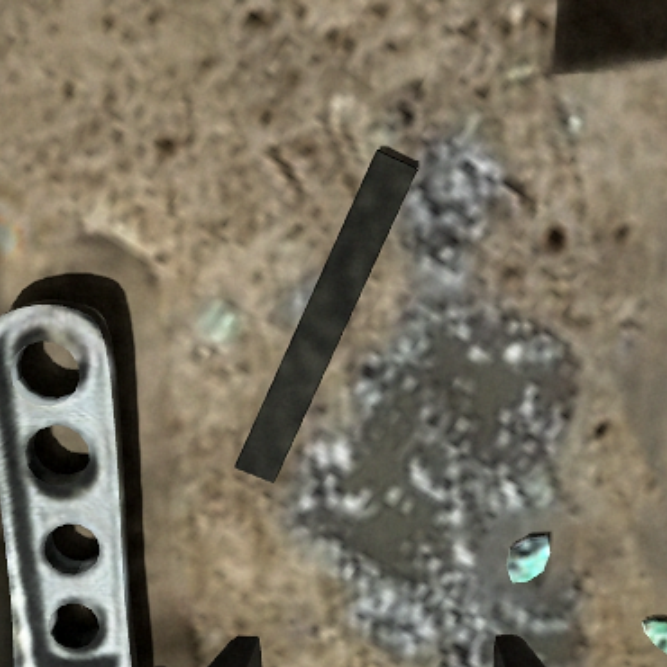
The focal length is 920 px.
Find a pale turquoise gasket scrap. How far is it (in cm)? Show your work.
Position in the image: (530, 554)
Endpoints: (528, 539), (528, 580)
Apparent size = 580 - 539 = 41 px
True size ≈ 1.1 cm
Depth = focal length × true size / apparent size = 920 × 1.1 / 41 = 24.7 cm
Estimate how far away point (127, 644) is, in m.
0.229
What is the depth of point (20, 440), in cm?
21.7
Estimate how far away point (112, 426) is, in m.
0.218
